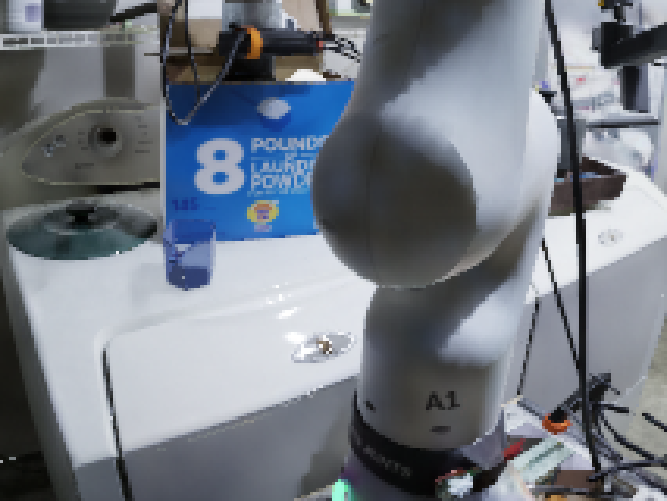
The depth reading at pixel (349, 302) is 80 cm.
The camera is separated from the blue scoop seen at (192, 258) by 71 cm.
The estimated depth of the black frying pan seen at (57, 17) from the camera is 92 cm.
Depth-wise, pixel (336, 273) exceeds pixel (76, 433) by 27 cm.
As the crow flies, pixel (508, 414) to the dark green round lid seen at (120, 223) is 62 cm.
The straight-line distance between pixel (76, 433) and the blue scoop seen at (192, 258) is 26 cm.
